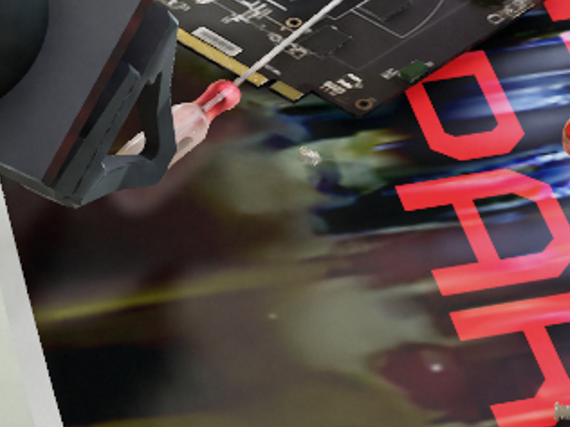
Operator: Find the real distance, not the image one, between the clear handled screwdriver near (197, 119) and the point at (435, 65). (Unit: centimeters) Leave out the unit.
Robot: 9
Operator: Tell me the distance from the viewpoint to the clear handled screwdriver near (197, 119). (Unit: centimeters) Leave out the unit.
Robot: 109
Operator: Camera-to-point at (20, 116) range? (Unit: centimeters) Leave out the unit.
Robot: 95
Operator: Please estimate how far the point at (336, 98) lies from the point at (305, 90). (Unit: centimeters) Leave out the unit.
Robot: 1
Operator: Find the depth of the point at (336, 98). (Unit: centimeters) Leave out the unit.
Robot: 111
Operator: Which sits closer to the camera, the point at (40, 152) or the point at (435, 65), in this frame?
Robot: point at (40, 152)
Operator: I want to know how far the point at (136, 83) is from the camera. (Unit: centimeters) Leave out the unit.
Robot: 97
